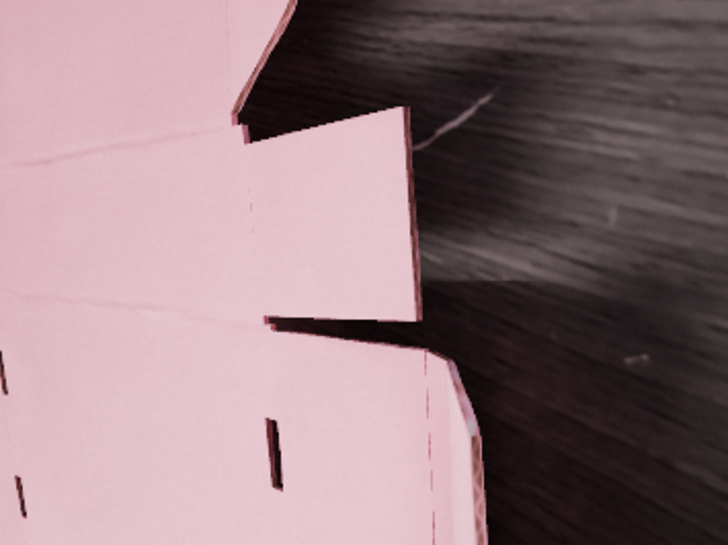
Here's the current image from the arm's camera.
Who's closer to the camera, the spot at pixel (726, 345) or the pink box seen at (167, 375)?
Of the spot at pixel (726, 345) and the pink box seen at (167, 375), the shallower in depth is the spot at pixel (726, 345).
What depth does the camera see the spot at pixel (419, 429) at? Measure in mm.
The spot at pixel (419, 429) appears at a camera distance of 113mm.
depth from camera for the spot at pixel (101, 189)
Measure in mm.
The spot at pixel (101, 189) sits 184mm from the camera.
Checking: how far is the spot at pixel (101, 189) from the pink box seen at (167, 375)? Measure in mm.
From the spot at pixel (101, 189) to the pink box seen at (167, 375) it is 51mm.
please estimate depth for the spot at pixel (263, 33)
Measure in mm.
The depth of the spot at pixel (263, 33) is 123mm.
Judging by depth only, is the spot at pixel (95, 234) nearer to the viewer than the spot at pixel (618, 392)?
no
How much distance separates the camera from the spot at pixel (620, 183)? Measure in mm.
The range from the camera to the spot at pixel (620, 183) is 111mm.
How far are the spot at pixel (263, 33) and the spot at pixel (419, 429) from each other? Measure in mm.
The actual distance between the spot at pixel (263, 33) and the spot at pixel (419, 429) is close to 73mm.
